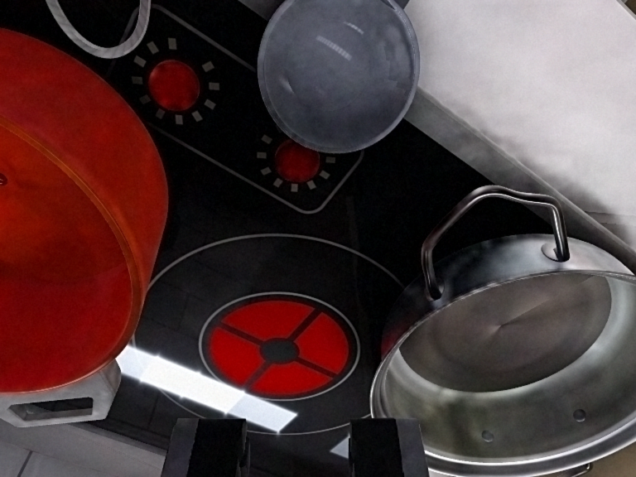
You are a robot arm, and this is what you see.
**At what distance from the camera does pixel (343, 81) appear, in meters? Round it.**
0.12 meters

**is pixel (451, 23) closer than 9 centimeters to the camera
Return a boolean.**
False

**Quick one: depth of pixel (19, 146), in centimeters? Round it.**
13 centimeters

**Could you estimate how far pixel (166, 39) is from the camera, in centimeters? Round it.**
12 centimeters

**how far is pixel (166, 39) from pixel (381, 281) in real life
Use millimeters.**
95 millimeters

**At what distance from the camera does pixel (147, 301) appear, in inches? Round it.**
7 inches

